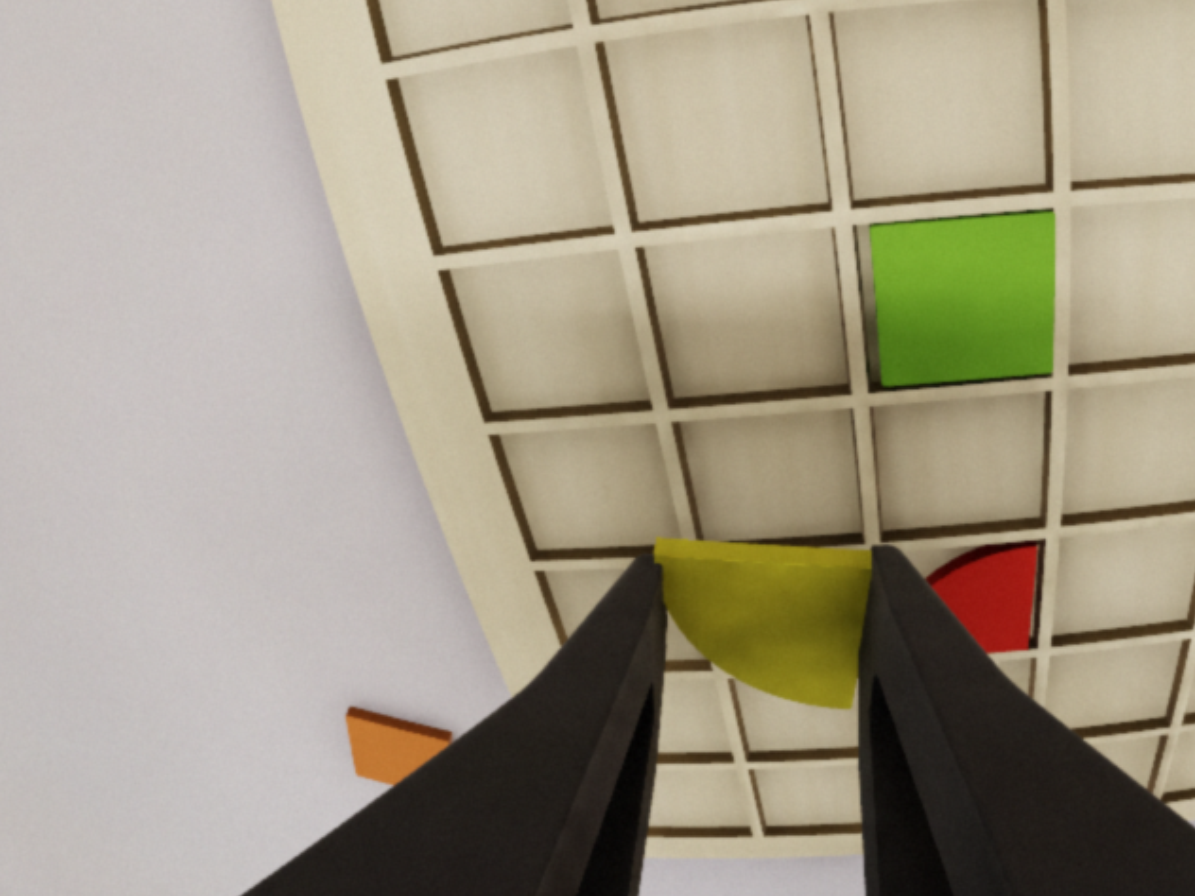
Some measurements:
the green square tile at (997, 278) grasp width: 0.025 m
Distance (the green square tile at (997, 278), the yellow quarter round tile at (787, 617)): 0.053 m
